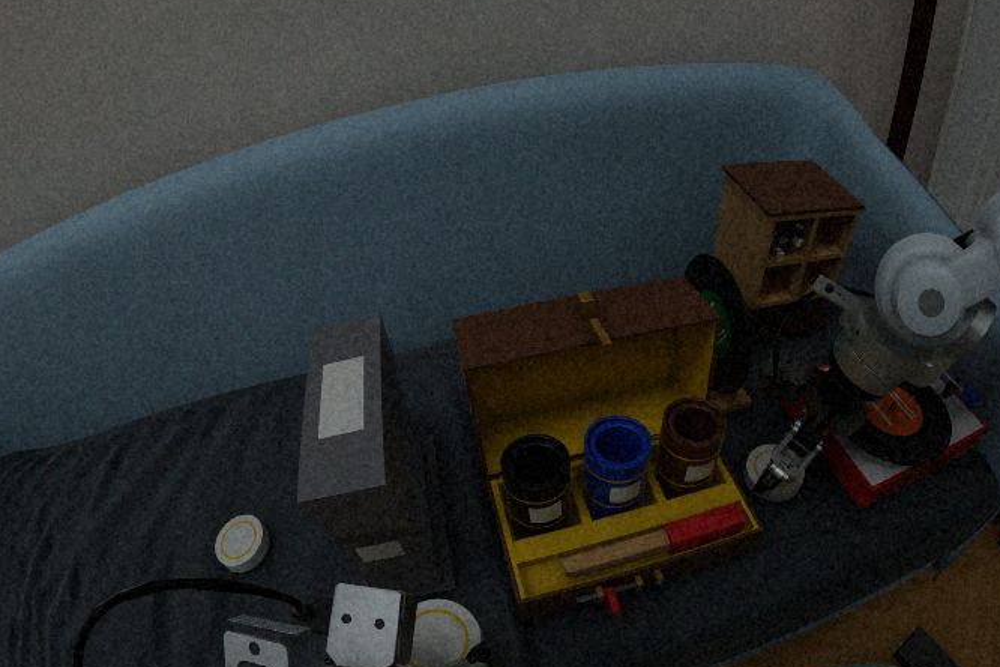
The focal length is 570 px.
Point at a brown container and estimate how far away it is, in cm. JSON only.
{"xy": [673, 473], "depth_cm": 55.7}
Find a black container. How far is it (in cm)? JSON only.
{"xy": [536, 511], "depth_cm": 51.3}
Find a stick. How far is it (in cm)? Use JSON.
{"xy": [733, 519], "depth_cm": 52.7}
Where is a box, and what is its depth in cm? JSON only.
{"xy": [416, 574], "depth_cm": 50.8}
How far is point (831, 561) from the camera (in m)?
0.562
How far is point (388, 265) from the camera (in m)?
0.817
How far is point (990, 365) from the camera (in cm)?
61.3
